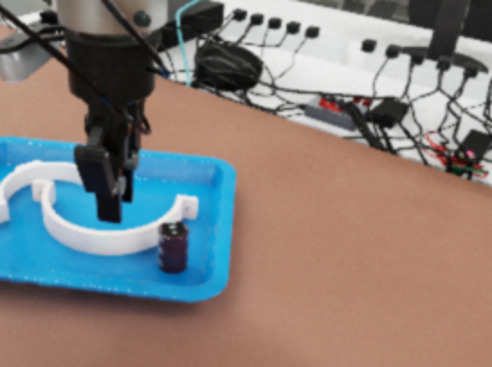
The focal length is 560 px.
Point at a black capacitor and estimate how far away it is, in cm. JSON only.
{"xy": [168, 252], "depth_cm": 56.1}
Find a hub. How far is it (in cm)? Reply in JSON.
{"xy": [334, 112], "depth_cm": 90.9}
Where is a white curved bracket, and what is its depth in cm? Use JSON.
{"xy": [85, 241], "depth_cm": 59.0}
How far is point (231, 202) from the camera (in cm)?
64.5
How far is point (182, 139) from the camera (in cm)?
83.8
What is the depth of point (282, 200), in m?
0.713
